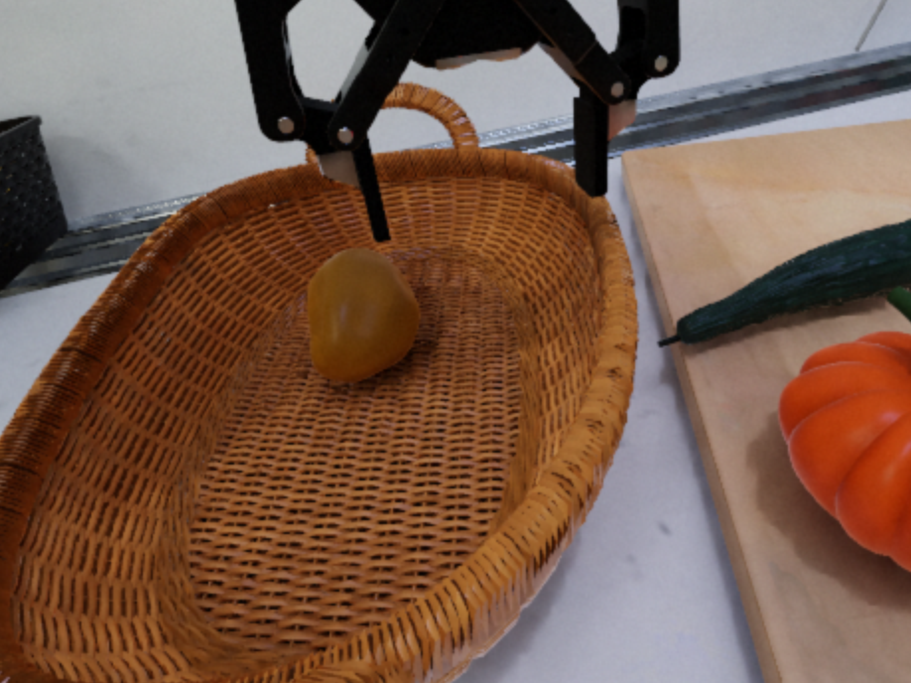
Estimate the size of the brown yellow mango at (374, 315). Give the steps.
True span: about 6.2 cm
Edges: (307, 315), (420, 315)
Span in the image = 420 - 307 = 113 px
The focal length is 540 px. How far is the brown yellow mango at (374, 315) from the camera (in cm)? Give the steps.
Depth = focal length * true span / span in the image = 540 * 6.2 / 113 = 29.6 cm
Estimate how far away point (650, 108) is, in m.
0.672
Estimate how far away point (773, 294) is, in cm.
26.1
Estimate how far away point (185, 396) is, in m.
0.303
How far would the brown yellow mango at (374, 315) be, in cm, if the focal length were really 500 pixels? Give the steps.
Depth = focal length * true span / span in the image = 500 * 6.2 / 113 = 27.4 cm
